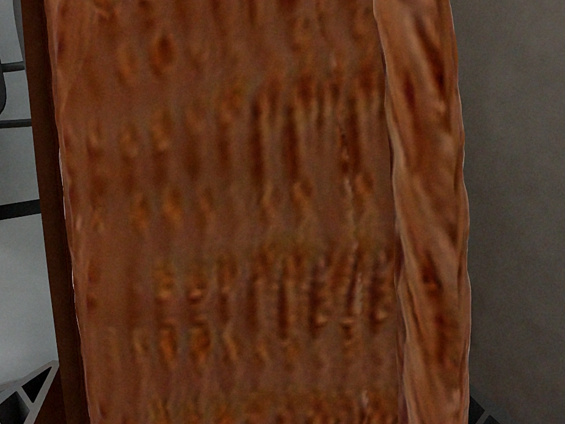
the surface at <480, 58> camera range ... 19 centimeters.
the surface at <385, 234> z distance from camera ... 12 centimeters.
the surface at <259, 387> depth value ... 12 centimeters.
distance camera to the surface at <85, 321> ... 12 centimeters.
nearest pick (the surface at <526, 171>, the surface at <210, 137>) ... The surface at <210, 137>.
camera depth of the surface at <102, 104> ... 12 centimeters.
3D distance between the surface at <259, 387> and the surface at <210, 137> ... 4 centimeters.
